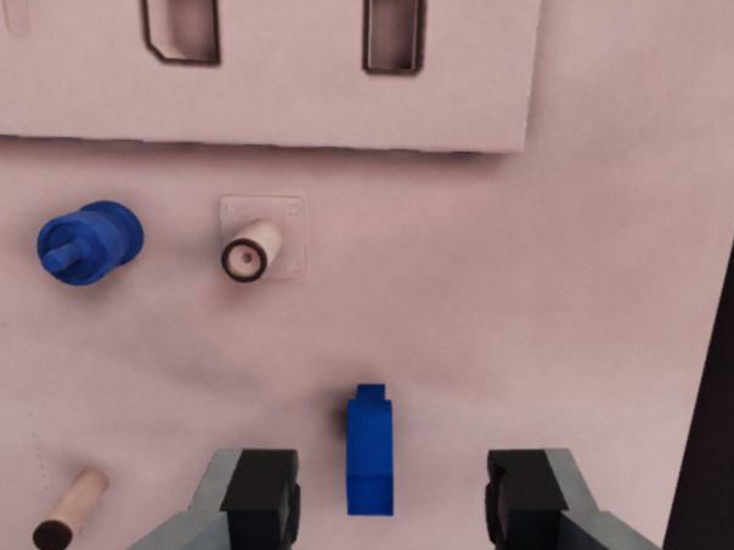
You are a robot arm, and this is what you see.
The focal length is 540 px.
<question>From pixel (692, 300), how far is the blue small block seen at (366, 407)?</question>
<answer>Roughly 7.6 centimeters.</answer>
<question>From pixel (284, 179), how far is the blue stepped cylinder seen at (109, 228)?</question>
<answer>Roughly 3.4 centimeters.</answer>
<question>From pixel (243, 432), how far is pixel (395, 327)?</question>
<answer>Roughly 4.5 centimeters.</answer>
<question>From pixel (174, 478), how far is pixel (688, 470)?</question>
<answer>Roughly 13.1 centimeters.</answer>
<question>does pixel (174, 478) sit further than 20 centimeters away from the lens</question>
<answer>Nope.</answer>
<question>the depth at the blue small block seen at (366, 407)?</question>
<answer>Roughly 11.4 centimeters.</answer>
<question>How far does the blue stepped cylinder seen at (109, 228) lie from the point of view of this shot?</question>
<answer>Roughly 10.3 centimeters.</answer>
